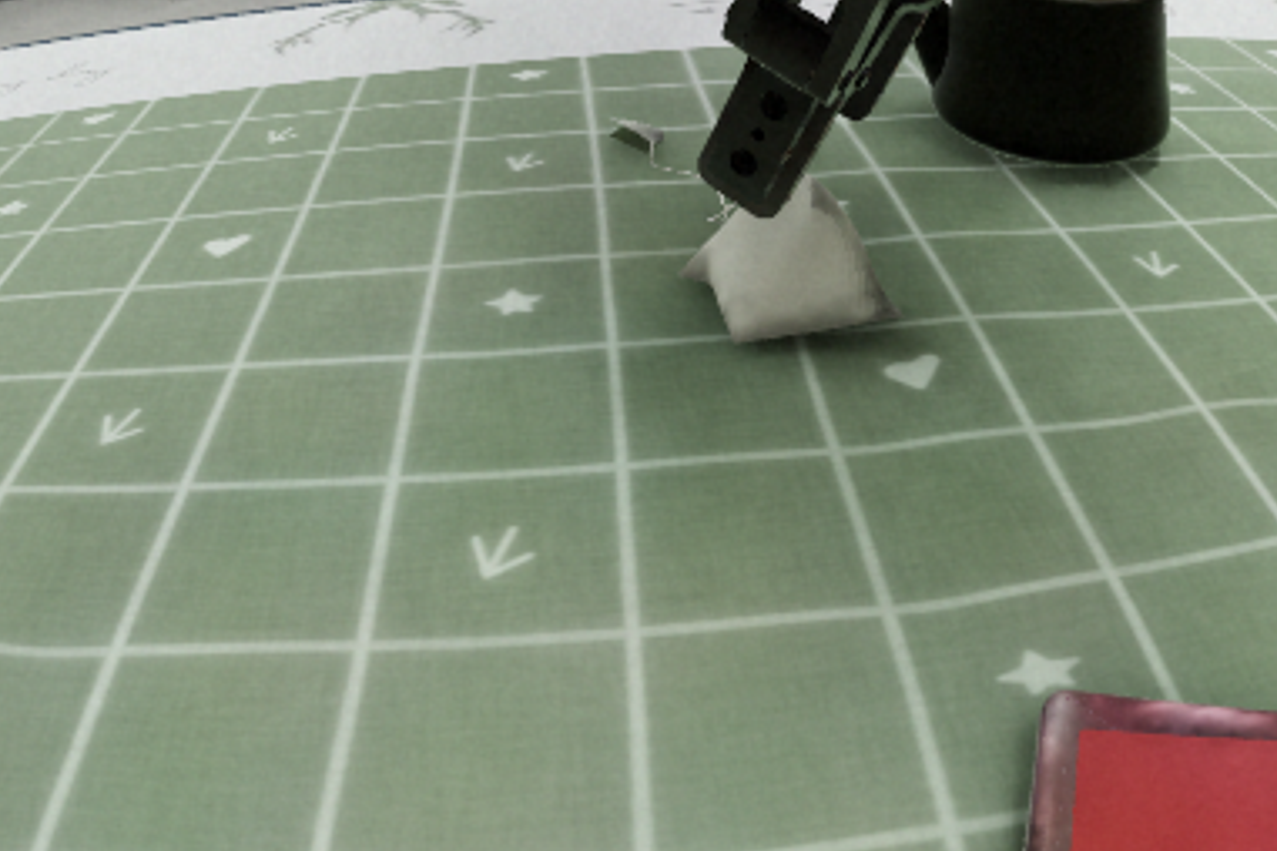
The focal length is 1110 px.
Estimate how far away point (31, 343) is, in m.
0.311
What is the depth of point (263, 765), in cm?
17.7
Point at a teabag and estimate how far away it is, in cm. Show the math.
Position in the image: (785, 249)
Endpoints: (722, 314), (861, 240)
Apparent span = √((861 − 722)² + (314 − 240)²) = 157 px
True span ≈ 4.0 cm
Depth = focal length × true span / apparent span = 1110 × 4.0 / 157 = 28.3 cm
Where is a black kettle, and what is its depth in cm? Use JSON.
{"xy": [1104, 51], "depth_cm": 33.0}
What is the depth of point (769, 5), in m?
0.199
